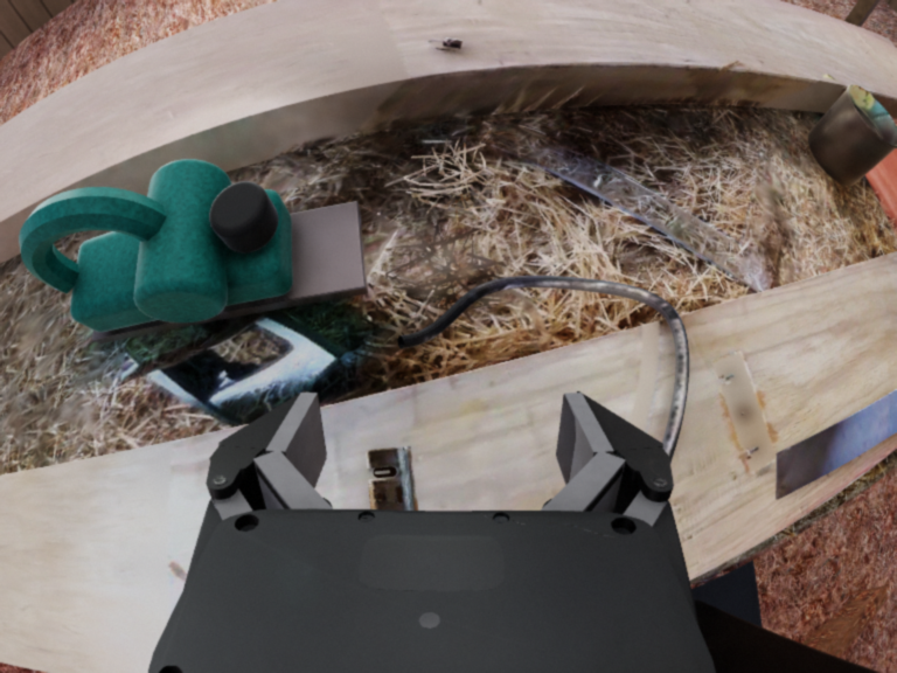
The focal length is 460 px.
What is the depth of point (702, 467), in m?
0.26
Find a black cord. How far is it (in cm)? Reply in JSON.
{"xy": [597, 285], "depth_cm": 30.8}
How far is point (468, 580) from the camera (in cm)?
6.4
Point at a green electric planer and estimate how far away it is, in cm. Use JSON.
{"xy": [250, 250], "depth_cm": 29.1}
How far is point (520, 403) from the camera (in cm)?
26.7
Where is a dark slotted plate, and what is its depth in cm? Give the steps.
Location: (400, 497)
Endpoints: (369, 482), (414, 477)
Apparent size = √((414 − 369)² + (482 − 477)²) = 45 px
Real size ≈ 2.6 cm
Depth = focal length × real size ÷ apparent size = 460 × 2.6 ÷ 45 = 26.6 cm
